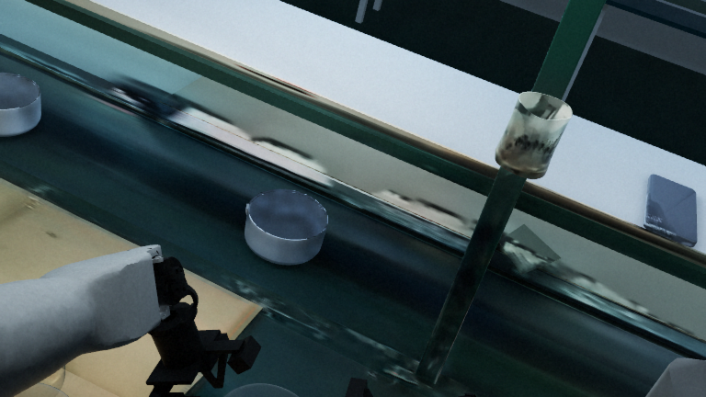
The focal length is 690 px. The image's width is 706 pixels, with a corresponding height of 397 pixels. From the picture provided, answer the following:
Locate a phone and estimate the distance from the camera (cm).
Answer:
(662, 200), 109.1 cm

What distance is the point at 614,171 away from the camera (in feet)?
3.789

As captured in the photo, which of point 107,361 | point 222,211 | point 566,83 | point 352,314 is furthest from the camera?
point 222,211

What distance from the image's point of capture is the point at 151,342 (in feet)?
3.924

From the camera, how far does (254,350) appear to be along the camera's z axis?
906 millimetres

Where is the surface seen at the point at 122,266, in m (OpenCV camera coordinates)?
(-0.252, 0.075, 0.757)

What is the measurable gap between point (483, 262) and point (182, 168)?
822 millimetres

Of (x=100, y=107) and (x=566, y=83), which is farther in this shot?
(x=100, y=107)

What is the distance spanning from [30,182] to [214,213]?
0.387 m

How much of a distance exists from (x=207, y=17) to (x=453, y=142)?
52.4 centimetres

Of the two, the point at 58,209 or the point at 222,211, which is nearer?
the point at 58,209

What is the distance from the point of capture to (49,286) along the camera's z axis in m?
0.679

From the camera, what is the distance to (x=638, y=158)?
1.213 m

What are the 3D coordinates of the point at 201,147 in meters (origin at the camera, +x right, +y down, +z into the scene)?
(-0.374, -0.126, 1.714)

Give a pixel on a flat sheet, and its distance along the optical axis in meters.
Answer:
[513, 243], 1.667 meters

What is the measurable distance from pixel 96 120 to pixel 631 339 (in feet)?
4.417

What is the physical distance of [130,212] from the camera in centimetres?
146.4

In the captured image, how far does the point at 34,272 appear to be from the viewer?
1.263 m

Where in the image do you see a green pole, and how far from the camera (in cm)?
(534, 148), 90.1 cm

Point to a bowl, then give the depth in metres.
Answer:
[286,230], 1.526 metres

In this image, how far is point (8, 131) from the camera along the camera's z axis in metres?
1.557
